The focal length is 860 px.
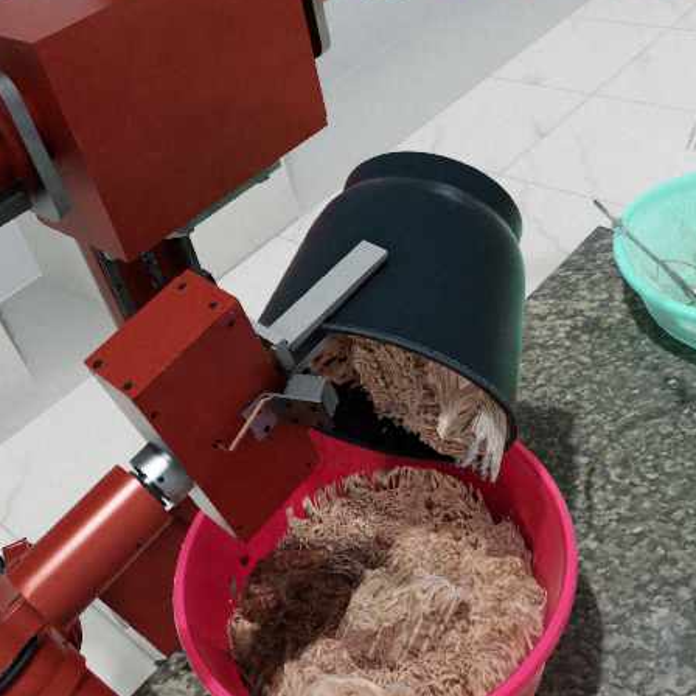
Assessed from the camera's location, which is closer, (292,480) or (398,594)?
(292,480)

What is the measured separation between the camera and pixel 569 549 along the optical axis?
0.600m

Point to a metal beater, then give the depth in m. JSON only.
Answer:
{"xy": [614, 224], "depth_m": 0.933}

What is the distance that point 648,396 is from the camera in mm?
899

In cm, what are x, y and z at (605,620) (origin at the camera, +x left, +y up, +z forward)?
(-21.7, -23.0, 72.3)

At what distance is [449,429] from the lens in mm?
554

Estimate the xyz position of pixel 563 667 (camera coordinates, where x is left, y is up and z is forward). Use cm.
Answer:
(-17.5, -26.0, 70.0)

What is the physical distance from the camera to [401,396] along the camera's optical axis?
0.662 metres

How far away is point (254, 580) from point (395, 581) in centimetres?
13.9

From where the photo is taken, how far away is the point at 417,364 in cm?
64.0

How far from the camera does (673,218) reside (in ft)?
3.343

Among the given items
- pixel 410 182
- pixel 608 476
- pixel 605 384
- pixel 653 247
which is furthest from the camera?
pixel 653 247

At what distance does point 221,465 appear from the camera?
1.588 feet

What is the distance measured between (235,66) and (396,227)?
0.413 meters

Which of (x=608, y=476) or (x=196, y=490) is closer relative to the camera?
(x=196, y=490)

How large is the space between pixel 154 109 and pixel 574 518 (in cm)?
55.4

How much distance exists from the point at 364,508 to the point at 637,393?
0.338 meters

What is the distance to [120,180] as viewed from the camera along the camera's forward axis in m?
0.824
